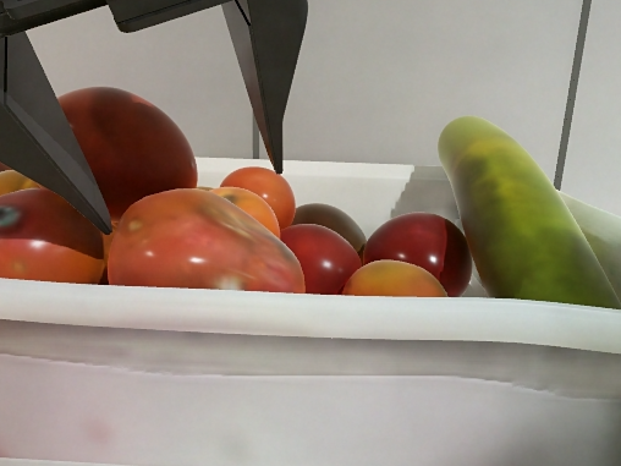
Between the green cucumber seen at (527, 207) and the spot at pixel (536, 118), the one that lies farther from the camera is the spot at pixel (536, 118).
The camera's distance to the spot at pixel (467, 382) comes out to 7.7 inches.
The spot at pixel (542, 164) is at a depth of 23.5 inches.
In the real scene, the green cucumber seen at (527, 207) and the spot at pixel (536, 118) are separated by 12.5 inches, point to point.
Taking depth into account, the spot at pixel (59, 329) and the spot at pixel (438, 28) are 19.9 inches apart.
